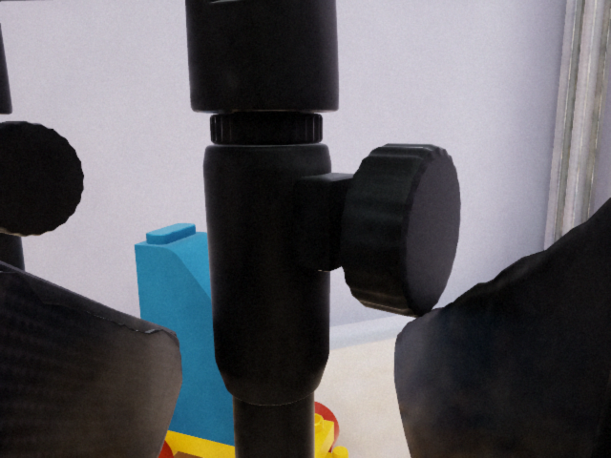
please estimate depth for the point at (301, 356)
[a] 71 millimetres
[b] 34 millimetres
a
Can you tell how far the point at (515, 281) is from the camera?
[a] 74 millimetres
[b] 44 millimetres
b
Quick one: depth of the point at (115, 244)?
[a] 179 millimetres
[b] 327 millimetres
b
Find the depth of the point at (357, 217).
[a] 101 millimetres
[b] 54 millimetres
b
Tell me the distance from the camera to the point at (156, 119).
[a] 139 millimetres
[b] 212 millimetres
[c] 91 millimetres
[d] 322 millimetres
d
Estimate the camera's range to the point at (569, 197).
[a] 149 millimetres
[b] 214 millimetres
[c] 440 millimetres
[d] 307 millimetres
c
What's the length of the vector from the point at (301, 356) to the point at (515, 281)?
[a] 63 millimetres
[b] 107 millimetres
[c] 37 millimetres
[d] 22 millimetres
c
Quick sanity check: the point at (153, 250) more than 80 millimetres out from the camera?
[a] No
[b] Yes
b
